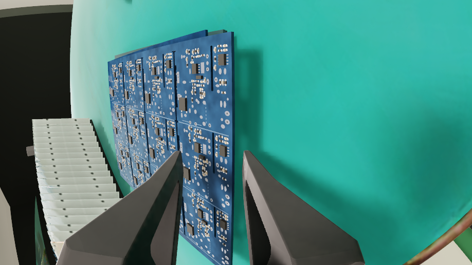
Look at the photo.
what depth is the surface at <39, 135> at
35.1 cm
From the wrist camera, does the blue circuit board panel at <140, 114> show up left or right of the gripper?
left
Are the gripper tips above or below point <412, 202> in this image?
above
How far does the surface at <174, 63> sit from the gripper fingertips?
6.1 cm
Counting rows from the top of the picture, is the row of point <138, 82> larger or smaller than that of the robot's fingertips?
smaller
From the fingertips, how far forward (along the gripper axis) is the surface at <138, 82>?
8.4 cm
